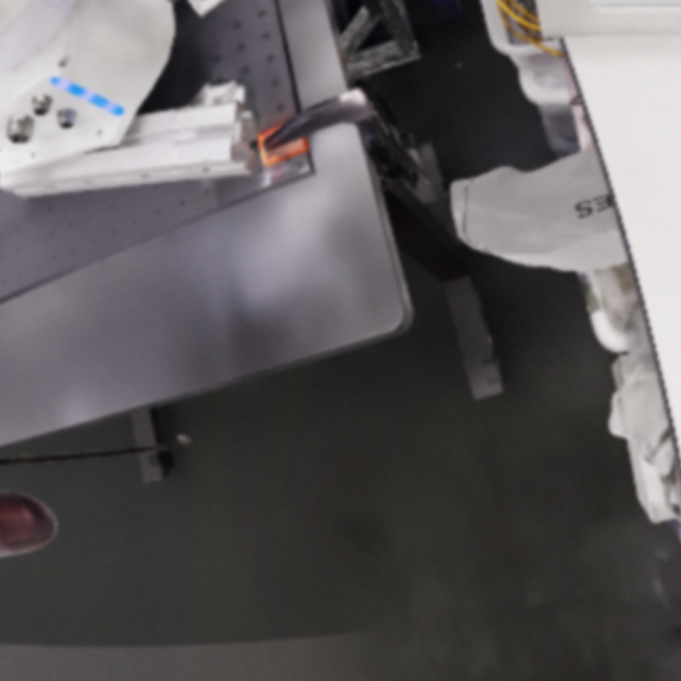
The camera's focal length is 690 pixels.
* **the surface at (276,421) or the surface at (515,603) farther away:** the surface at (276,421)
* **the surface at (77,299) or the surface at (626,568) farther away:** the surface at (626,568)
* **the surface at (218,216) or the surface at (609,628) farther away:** the surface at (609,628)
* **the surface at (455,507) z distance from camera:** 1.6 m
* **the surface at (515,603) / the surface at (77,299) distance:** 1.3 m
